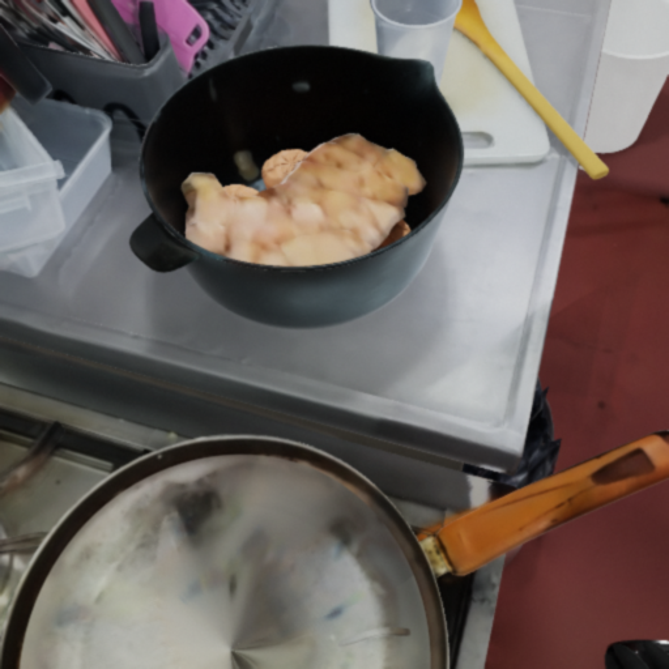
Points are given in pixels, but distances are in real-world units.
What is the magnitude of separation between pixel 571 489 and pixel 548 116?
0.331m

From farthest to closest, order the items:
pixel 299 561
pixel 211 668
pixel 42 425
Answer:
pixel 42 425 > pixel 299 561 > pixel 211 668

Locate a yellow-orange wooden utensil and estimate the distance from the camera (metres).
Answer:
(469, 28), 0.705 metres

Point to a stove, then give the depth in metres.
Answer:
(114, 429), 0.584 metres

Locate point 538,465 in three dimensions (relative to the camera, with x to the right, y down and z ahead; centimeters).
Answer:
(29.6, 19.0, 108.1)

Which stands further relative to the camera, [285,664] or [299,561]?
[299,561]

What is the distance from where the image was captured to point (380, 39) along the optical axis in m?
0.600

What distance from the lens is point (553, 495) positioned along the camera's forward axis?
459 millimetres

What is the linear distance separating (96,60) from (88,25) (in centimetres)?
4.3

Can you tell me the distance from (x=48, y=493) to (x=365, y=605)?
0.865 ft

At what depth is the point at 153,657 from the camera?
1.529ft

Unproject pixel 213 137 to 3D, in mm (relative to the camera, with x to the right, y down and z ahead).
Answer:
(-94, -152, 578)

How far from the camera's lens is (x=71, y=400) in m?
0.623

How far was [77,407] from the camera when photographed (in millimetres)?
596

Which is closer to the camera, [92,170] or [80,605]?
[80,605]

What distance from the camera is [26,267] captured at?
1.818 feet

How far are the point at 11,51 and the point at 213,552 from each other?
35.8 cm

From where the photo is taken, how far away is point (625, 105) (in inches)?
66.60

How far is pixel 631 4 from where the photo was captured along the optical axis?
1730mm
